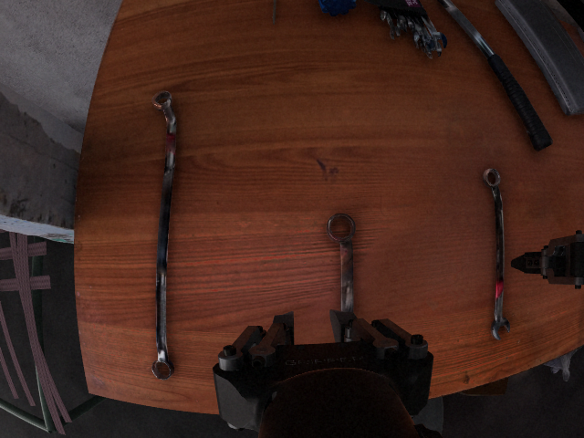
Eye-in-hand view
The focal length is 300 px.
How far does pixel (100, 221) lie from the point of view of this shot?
About 302 millimetres from the camera.
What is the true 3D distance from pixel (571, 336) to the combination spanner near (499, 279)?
That's roughly 187 millimetres.
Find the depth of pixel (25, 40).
378 millimetres, roughly.
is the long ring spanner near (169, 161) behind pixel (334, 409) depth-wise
yes
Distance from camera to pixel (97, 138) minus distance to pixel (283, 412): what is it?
By about 248 millimetres.
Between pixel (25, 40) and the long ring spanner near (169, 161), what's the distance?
Straight line: 552 millimetres.
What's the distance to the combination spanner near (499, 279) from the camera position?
Maybe 276 millimetres.
